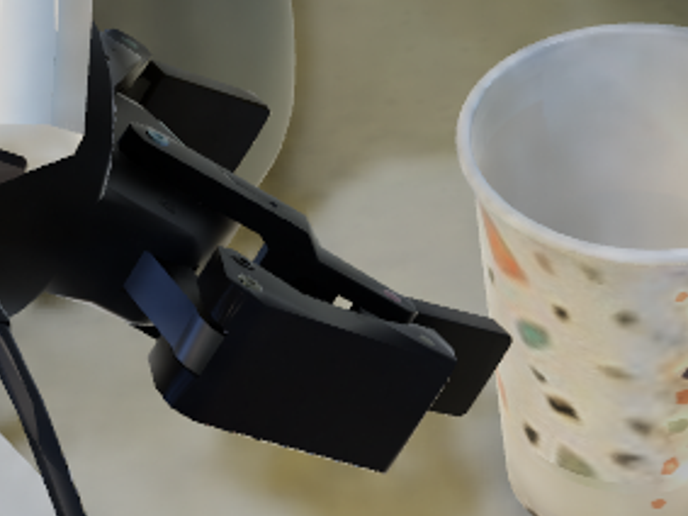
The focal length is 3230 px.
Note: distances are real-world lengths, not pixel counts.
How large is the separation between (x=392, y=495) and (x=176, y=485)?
0.055m

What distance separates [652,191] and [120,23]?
140mm

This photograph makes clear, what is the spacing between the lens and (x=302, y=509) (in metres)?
0.810

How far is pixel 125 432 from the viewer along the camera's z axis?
83.0 centimetres

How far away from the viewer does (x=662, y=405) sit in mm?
756

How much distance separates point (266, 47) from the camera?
2.830 feet

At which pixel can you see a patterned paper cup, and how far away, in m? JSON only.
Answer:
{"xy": [579, 195], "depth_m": 0.802}

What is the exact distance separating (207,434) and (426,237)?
0.314 ft

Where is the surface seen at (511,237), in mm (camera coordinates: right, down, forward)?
(38, -5, 734)

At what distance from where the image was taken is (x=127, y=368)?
0.848m

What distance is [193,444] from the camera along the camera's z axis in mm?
827

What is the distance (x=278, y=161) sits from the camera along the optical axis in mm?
910

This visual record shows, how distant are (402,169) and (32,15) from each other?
0.396m

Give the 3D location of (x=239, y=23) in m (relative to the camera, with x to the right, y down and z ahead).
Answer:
(-0.027, -0.061, 0.846)

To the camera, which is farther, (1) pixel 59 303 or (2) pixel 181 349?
(1) pixel 59 303

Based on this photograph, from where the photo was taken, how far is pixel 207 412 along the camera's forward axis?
23.62 inches
